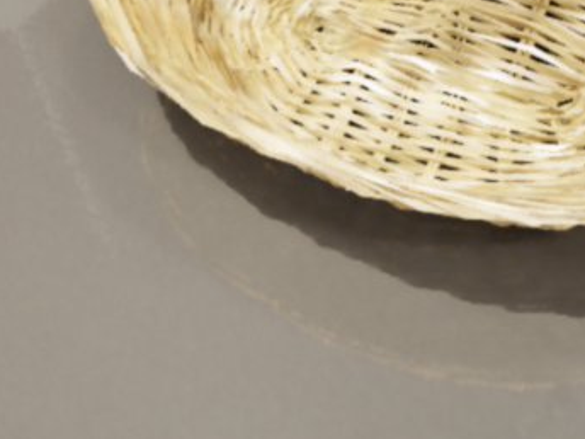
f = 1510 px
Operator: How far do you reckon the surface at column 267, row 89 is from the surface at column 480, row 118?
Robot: I'd say 2.8 inches.
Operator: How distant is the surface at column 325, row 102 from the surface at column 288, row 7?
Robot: Looks like 1.6 inches.
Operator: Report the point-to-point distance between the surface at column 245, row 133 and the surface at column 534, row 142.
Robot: About 4.1 inches apart.
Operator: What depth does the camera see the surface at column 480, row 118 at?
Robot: Around 18.9 inches.
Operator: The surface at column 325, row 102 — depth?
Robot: Approximately 19.3 inches.
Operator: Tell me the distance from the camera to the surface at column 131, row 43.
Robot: Close to 17.3 inches.
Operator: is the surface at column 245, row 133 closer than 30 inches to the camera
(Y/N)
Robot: Y
